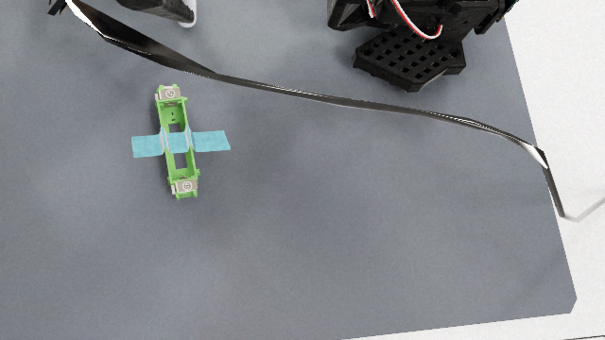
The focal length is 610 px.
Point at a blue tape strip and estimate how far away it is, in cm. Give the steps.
Pixel: (179, 143)
Endpoints: (132, 143), (225, 135)
Apparent size = √((225 - 132)² + (143 - 135)²) = 93 px
Physical size ≈ 6.8 cm
Depth = focal length × physical size / apparent size = 610 × 6.8 / 93 = 44.6 cm
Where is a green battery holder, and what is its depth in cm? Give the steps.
Pixel: (171, 103)
Endpoints: (156, 109), (185, 108)
Apparent size = √((185 - 156)² + (109 - 108)²) = 29 px
Physical size ≈ 2.1 cm
Depth = focal length × physical size / apparent size = 610 × 2.1 / 29 = 44.2 cm
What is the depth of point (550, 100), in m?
0.51
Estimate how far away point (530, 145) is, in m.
0.33
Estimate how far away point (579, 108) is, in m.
0.51
